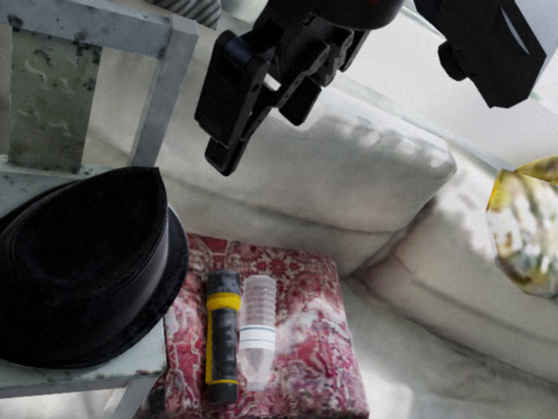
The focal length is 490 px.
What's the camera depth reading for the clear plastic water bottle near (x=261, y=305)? 33.6 inches
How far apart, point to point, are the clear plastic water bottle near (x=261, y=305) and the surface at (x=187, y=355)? 6.1 inches
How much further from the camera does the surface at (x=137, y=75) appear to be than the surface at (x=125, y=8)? 11.1 inches
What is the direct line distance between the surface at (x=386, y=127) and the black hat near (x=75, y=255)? 24.9 inches
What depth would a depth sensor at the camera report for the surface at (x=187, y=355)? 30.5 inches
